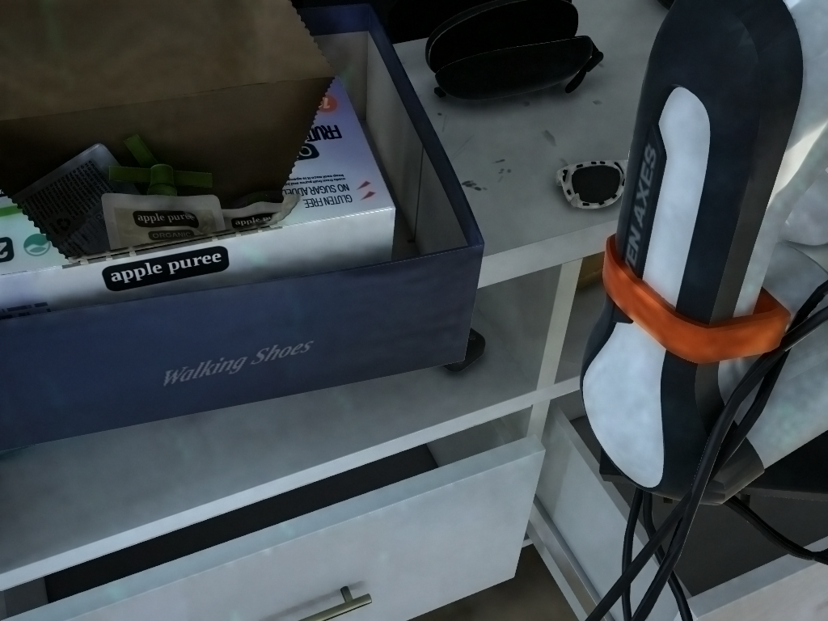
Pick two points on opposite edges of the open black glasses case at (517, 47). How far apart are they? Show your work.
Actual size ≈ 15.9 cm
Edge pixels: (425, 55), (593, 42)
Size in the image = √((593 − 425)² + (55 − 42)²) = 169 px
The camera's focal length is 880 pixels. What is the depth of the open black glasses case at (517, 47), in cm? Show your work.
Distance = focal length × actual size / size in the image = 880 × 15.9 / 169 = 82.8 cm
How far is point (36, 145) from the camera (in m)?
0.558
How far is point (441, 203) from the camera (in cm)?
59.9
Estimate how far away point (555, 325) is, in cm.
78.0
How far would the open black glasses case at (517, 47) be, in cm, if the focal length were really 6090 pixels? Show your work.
Distance = focal length × actual size / size in the image = 6090 × 15.9 / 169 = 573.0 cm
